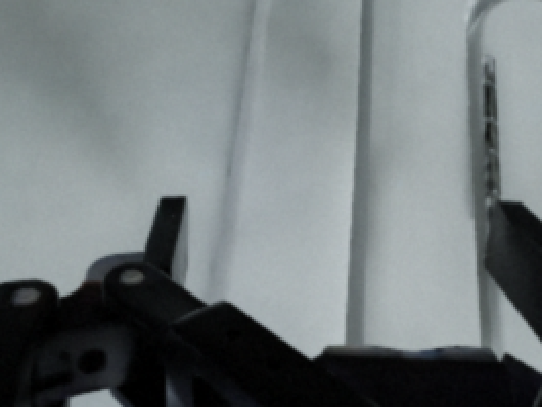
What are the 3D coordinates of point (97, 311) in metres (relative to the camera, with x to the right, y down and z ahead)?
(-0.033, 0.020, 0.111)

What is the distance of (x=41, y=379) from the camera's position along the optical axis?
4.30 inches

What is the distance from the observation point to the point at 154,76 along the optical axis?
0.196m

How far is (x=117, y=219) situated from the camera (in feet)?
0.586

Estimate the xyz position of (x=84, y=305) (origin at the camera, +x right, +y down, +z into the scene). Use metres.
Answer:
(-0.036, 0.019, 0.113)

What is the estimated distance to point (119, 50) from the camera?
19.6 cm

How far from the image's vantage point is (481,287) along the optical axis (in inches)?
8.09

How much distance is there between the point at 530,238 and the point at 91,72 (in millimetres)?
143

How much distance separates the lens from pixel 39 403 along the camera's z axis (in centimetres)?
10.9

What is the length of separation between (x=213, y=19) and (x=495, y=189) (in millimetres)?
118

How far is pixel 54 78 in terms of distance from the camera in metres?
0.187

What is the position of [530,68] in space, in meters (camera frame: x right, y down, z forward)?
(0.102, -0.055, 0.226)

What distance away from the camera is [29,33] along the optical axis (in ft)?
0.620

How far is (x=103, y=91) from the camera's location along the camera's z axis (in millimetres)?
190
